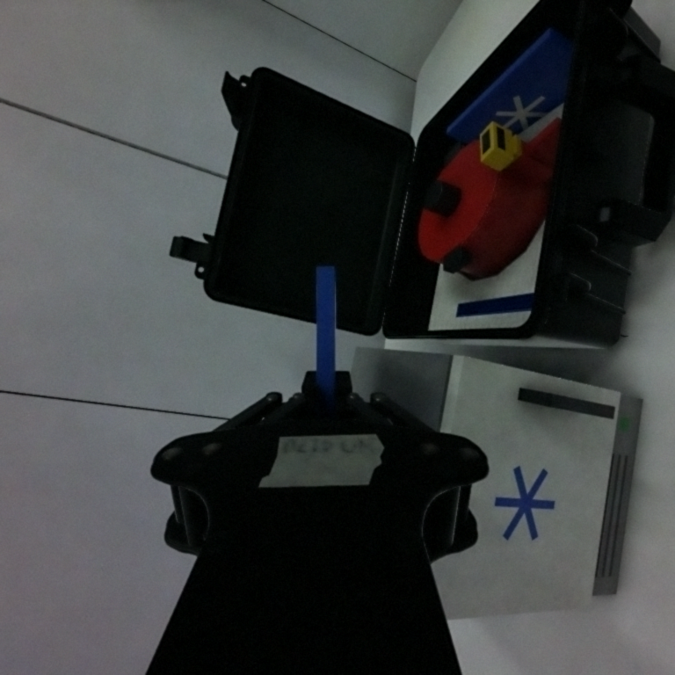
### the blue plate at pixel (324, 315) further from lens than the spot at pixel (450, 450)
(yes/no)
yes

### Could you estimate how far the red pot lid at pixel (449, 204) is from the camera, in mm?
roughly 303 millimeters

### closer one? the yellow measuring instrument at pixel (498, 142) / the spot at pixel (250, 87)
the yellow measuring instrument at pixel (498, 142)

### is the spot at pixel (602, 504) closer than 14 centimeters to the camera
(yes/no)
no

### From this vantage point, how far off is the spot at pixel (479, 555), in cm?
roughly 16.5 centimeters

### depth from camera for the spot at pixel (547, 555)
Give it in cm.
roughly 18.0 centimeters

